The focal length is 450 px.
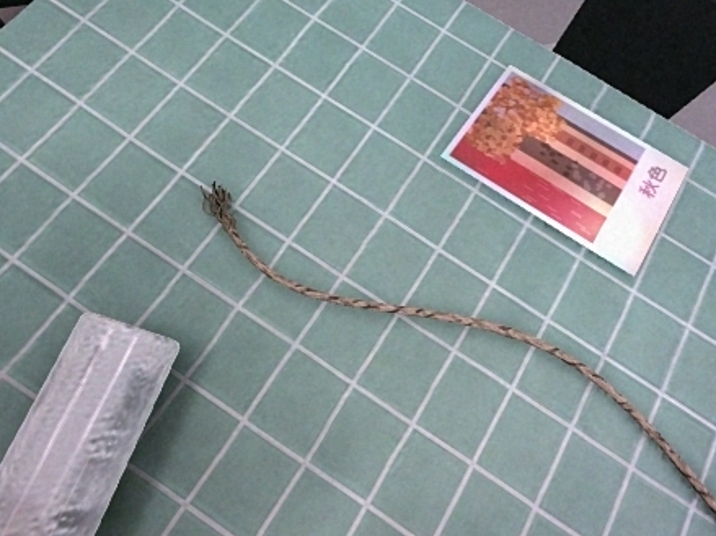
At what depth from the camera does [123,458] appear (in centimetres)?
20.8

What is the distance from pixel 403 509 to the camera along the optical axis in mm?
232

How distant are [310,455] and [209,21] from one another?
0.284 metres

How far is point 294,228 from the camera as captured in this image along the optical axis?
269 mm

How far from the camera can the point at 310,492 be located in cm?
23.2

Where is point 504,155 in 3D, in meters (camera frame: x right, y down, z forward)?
(0.097, -0.074, 0.287)

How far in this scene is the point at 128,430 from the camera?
0.677ft

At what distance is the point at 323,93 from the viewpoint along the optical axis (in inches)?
11.61

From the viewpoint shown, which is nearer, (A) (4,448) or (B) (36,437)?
(B) (36,437)

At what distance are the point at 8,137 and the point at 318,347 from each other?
223mm

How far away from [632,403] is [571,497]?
6.5cm

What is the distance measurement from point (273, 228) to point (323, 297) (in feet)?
0.172

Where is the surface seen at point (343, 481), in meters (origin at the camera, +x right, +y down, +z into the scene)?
(-0.007, 0.111, 0.234)

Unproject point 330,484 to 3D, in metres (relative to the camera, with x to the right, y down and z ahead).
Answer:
(-0.014, 0.112, 0.233)

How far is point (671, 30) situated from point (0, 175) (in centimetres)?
51.9

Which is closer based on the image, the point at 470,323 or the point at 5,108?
the point at 470,323

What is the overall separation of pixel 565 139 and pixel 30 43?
1.155 feet

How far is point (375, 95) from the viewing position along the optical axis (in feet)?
0.973

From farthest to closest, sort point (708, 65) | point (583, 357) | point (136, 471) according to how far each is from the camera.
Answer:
1. point (708, 65)
2. point (583, 357)
3. point (136, 471)

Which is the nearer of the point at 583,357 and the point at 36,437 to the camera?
the point at 36,437

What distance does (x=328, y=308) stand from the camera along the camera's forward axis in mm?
257

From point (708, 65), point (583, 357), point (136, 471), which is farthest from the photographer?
point (708, 65)

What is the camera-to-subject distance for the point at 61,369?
201 millimetres
